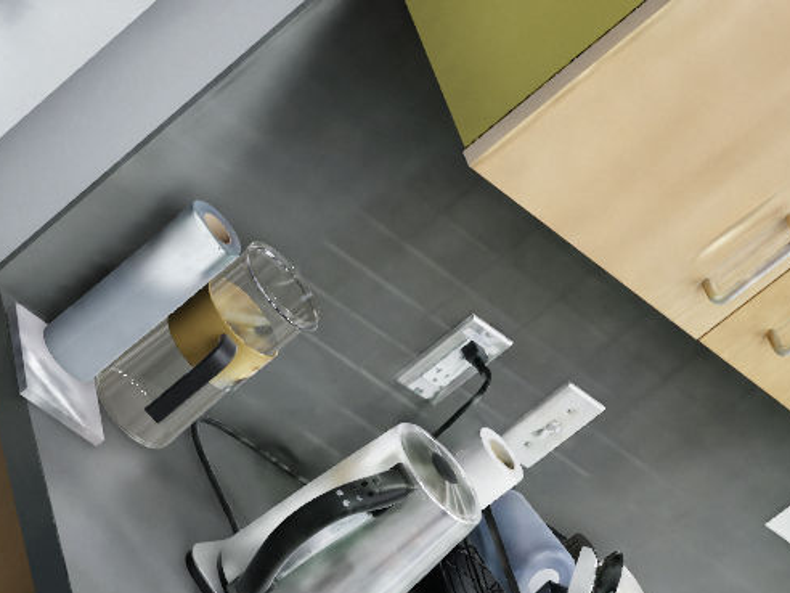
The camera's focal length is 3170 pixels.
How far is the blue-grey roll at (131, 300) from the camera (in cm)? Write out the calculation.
Physical size ≈ 21.2 cm
Edge pixels: (57, 363), (226, 221)
Apparent size = √((226 − 57)² + (363 − 221)²) = 221 px
Depth = focal length × physical size / apparent size = 3170 × 21.2 / 221 = 304.1 cm
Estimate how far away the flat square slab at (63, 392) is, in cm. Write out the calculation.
Physical size ≈ 13.7 cm
Edge pixels: (9, 331), (104, 439)
Apparent size = √((104 − 9)² + (439 − 331)²) = 144 px
Depth = focal length × physical size / apparent size = 3170 × 13.7 / 144 = 301.6 cm
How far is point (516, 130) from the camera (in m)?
2.679
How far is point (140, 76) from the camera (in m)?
3.044
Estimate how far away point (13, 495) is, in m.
2.909
